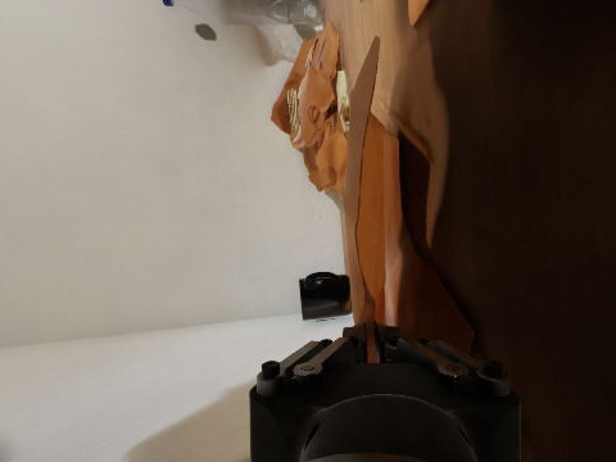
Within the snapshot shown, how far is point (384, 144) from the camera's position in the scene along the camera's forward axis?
35.1 cm

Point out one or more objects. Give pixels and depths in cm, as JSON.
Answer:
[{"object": "black mug", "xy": [326, 298], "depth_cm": 65.2}]

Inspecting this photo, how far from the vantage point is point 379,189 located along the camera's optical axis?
360 millimetres

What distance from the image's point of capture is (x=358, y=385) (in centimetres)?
12.1

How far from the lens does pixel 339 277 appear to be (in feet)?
2.144

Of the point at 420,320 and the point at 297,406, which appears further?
the point at 420,320

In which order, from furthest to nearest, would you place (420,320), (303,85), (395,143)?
(303,85) → (395,143) → (420,320)

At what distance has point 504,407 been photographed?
0.334 feet

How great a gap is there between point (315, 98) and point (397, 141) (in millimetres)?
305

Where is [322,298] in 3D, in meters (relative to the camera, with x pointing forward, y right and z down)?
(0.652, 0.031, 0.130)

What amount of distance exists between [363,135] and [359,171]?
2.2 cm

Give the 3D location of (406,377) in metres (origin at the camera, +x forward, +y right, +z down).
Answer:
(0.125, 0.038, 0.056)

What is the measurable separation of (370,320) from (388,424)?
0.145 meters

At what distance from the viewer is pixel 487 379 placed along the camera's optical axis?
0.107m

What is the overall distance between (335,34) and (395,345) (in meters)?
0.565

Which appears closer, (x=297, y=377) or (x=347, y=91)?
(x=297, y=377)

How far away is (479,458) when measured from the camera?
0.302ft

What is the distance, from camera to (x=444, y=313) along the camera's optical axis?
0.773 feet
